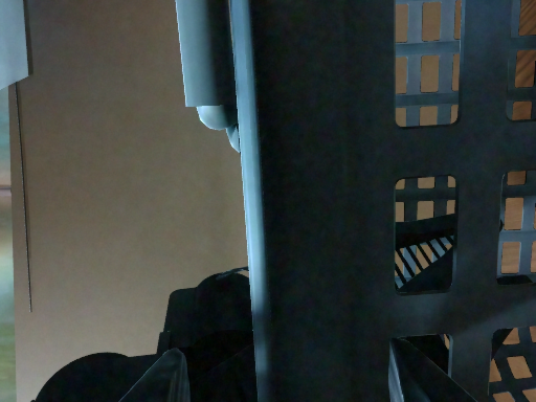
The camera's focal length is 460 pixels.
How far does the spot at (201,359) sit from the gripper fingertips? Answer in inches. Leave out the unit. 8.4
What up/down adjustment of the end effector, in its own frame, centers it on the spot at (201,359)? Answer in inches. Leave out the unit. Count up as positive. -5.6
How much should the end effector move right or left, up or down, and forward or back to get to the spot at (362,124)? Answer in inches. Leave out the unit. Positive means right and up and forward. [+0.6, +1.9, +0.7]
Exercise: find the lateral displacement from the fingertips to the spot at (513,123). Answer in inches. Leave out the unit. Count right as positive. +1.8
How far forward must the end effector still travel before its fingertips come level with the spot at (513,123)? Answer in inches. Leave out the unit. 0.7
